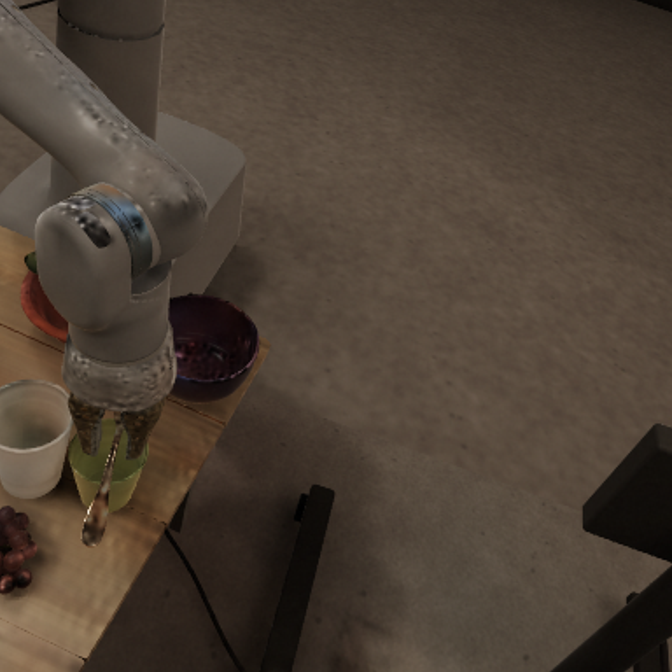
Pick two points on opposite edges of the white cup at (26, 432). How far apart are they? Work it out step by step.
Actual span ≈ 12.4 cm
Opposite edges: (26, 380), (26, 498)
Apparent span = 498 − 380 = 118 px
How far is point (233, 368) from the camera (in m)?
0.942
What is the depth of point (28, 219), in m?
1.301
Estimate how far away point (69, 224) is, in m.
0.489
